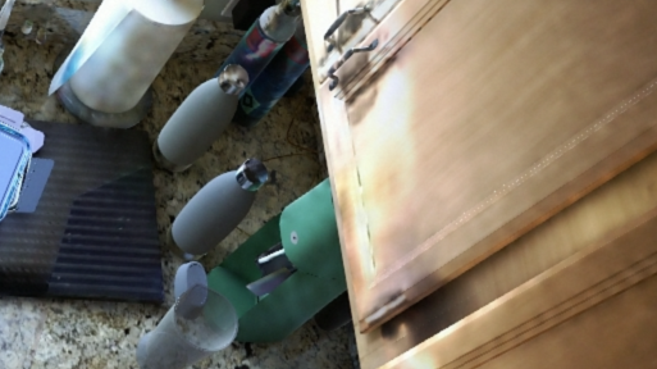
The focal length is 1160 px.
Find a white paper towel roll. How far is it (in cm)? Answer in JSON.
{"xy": [128, 55], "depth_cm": 186.7}
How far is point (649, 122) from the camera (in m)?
1.013
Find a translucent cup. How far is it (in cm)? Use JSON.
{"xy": [205, 329], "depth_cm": 183.2}
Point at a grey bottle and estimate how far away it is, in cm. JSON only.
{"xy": [210, 118], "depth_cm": 188.2}
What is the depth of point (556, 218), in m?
1.141
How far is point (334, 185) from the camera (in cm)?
154.5
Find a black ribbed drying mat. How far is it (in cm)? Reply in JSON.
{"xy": [91, 228], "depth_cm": 191.2}
